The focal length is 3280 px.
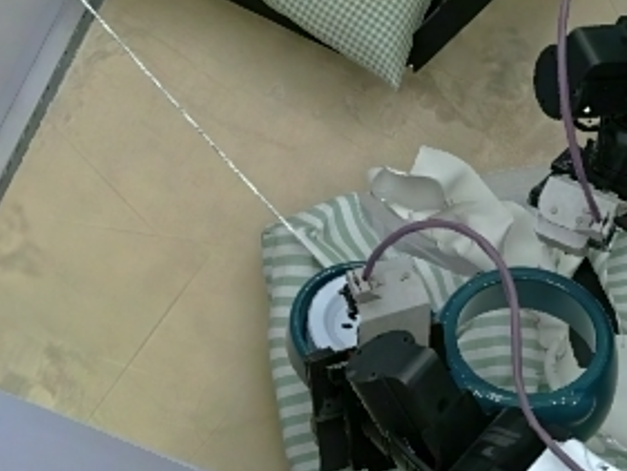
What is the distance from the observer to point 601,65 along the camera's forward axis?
7.786 feet

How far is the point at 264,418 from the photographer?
2755mm

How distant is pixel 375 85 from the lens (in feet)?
9.63

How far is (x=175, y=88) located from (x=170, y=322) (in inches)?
9.48

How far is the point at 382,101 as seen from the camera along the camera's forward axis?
292.7cm

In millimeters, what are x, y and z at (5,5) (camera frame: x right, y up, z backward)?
(-263, 196, -2807)

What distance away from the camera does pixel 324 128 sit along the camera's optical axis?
290.9 centimetres

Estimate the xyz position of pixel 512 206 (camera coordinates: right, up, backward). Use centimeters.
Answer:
(16.9, 2.5, -280.0)

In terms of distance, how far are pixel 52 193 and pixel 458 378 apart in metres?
0.49

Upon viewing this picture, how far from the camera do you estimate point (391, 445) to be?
7.852 feet

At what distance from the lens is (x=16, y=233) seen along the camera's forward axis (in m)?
2.84

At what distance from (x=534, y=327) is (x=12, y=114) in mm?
518

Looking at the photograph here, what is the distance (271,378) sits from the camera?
2.77 m

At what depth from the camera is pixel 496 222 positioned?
2.76 meters

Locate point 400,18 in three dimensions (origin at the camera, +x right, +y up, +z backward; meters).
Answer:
(0.075, 0.187, -2.839)
